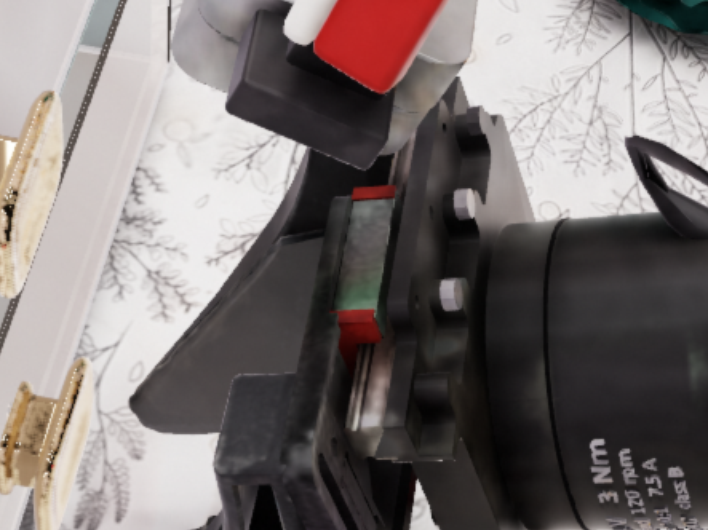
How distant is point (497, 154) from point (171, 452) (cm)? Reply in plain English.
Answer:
From point (171, 452) to point (497, 154) it is 15.3 centimetres.
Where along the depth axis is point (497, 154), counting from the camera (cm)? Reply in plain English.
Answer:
Relative to the camera, point (497, 154) sits at a depth of 36.1 centimetres.
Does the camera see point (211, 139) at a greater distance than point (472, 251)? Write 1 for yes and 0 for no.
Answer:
1
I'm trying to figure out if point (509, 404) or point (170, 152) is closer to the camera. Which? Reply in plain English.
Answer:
Comparing point (509, 404) and point (170, 152), the smaller distance from the camera belongs to point (509, 404).
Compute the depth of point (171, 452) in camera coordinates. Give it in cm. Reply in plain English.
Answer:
The depth of point (171, 452) is 48.0 centimetres.
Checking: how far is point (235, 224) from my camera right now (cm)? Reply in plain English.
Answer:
From the lens, point (235, 224) is about 53.0 centimetres away.
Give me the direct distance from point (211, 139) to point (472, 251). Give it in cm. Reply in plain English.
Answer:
Measured point to point, point (211, 139) and point (472, 251) are 22.0 centimetres apart.
